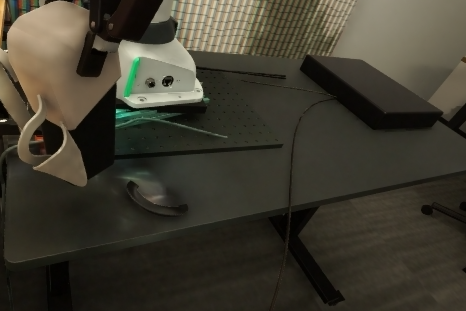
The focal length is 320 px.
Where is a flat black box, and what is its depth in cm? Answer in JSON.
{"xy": [390, 106], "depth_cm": 85.1}
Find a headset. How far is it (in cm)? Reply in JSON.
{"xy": [61, 29], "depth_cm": 24.7}
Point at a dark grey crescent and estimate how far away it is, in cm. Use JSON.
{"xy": [165, 209], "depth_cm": 44.7}
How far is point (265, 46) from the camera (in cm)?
178.2
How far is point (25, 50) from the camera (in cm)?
25.1
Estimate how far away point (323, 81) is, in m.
0.978
